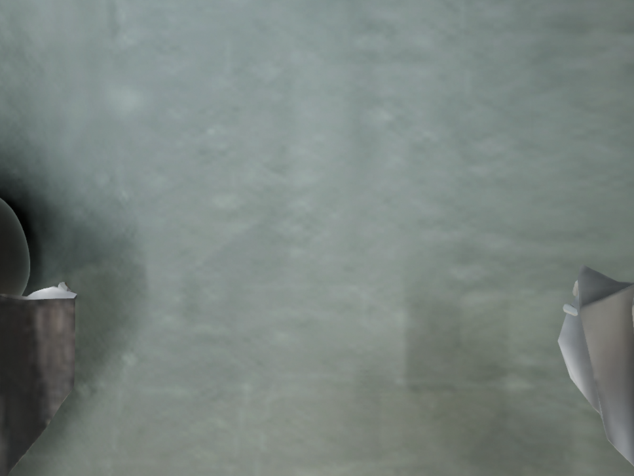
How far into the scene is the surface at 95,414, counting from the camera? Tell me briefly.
The surface at 95,414 lies at roughly 17.5 cm from the camera.

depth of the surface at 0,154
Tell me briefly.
The surface at 0,154 lies at roughly 17.0 cm from the camera.

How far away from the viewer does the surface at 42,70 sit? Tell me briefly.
In this image, the depth of the surface at 42,70 is roughly 16.5 cm.

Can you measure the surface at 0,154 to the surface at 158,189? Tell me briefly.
The surface at 0,154 and the surface at 158,189 sit about 4.4 cm from each other.

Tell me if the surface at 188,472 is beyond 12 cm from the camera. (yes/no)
Yes

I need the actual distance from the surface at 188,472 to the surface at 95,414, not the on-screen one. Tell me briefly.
Straight-line distance, the surface at 188,472 to the surface at 95,414: 2.9 cm.

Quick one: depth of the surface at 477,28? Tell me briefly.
The surface at 477,28 appears at a camera distance of 14.4 cm.

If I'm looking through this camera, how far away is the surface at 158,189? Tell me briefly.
The camera is separated from the surface at 158,189 by 16.3 cm.

